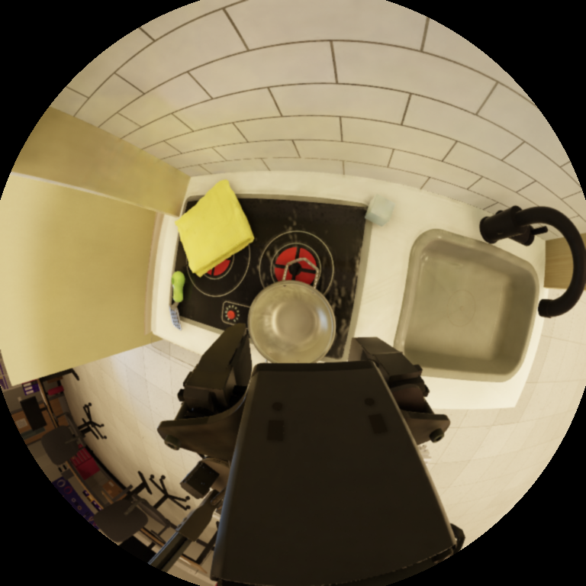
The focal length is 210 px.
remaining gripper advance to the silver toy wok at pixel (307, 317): 12.6 centimeters
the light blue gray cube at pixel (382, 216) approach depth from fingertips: 11.6 centimeters
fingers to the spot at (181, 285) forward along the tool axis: 16.8 centimeters
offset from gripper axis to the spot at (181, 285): left 16.5 centimeters, down 1.5 centimeters
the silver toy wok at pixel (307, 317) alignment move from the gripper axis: right 1.3 centimeters, down 4.3 centimeters
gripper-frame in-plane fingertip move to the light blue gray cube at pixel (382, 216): right 8.9 centimeters, up 7.6 centimeters
